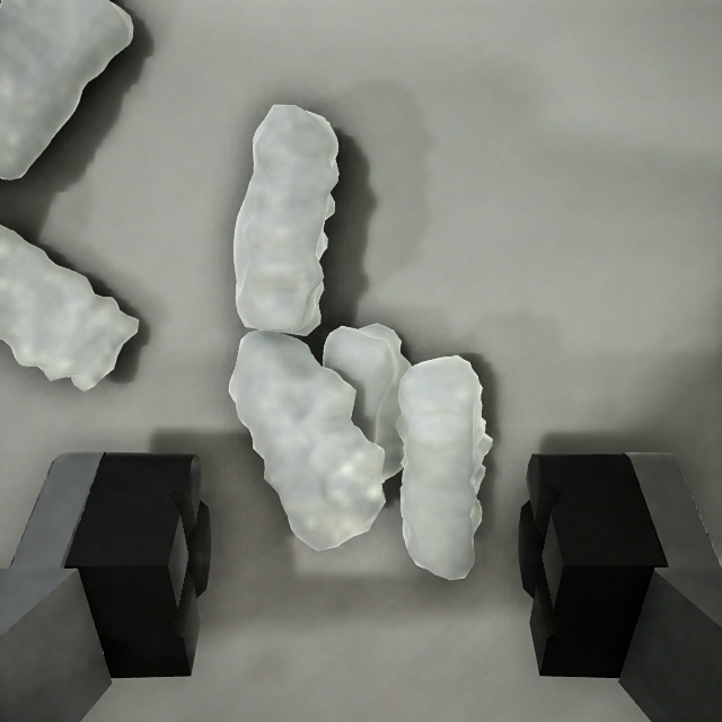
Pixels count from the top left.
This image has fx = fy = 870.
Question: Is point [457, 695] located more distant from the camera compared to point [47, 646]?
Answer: Yes

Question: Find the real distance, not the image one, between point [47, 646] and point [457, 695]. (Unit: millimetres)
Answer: About 68 mm

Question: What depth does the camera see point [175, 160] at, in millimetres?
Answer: About 101 mm

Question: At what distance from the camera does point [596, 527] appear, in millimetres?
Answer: About 82 mm

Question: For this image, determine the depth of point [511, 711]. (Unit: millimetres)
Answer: About 126 mm

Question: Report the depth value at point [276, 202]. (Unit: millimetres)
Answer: About 85 mm

